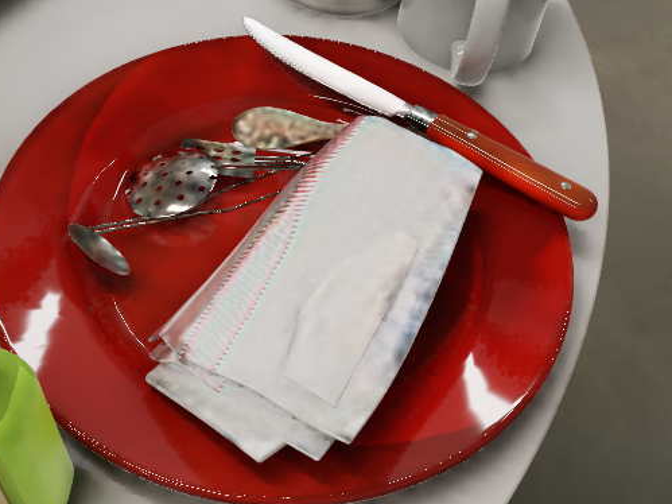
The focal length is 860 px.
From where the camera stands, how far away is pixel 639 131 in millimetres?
1571

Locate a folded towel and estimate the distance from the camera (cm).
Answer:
(306, 271), 34.6 cm

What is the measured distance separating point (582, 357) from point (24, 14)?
0.990 metres

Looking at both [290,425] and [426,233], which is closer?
[290,425]

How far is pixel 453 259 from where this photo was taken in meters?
0.403

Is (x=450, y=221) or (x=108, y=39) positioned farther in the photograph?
(x=108, y=39)

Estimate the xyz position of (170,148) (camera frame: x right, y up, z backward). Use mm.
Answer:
(-83, 52, -425)

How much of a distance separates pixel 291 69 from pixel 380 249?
0.143m

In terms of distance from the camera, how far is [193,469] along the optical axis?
309mm

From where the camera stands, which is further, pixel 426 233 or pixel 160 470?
pixel 426 233

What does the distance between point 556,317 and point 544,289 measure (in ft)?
0.052

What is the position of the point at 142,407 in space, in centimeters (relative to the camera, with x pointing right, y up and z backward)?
(-7.4, -5.9, -32.6)

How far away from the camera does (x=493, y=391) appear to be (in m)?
0.342

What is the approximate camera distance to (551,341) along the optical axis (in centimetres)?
35.6

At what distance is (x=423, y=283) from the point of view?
0.342 metres

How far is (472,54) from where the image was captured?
1.407 feet

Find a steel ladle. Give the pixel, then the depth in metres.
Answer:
[98, 256], 0.376 metres

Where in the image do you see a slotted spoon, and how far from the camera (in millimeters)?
(154, 173), 401 millimeters

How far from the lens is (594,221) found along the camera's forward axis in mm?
431

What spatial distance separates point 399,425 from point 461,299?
0.077 meters
